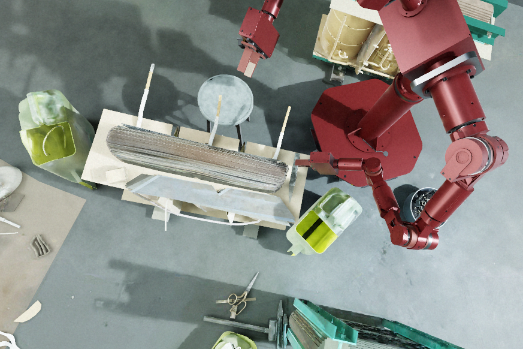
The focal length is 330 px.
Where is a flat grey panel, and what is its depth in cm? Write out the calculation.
Position in the image: (180, 187)
Opposite edges: (146, 184), (287, 207)
Size in the image = √((287 - 146)² + (207 - 184)²) = 143 px
Actual size ≈ 51.9 cm
Distance = focal length · actual size / size in the image = 330 · 51.9 / 143 = 119.8 cm
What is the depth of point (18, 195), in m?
1.656
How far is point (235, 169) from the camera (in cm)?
118.7
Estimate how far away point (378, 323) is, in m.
1.832
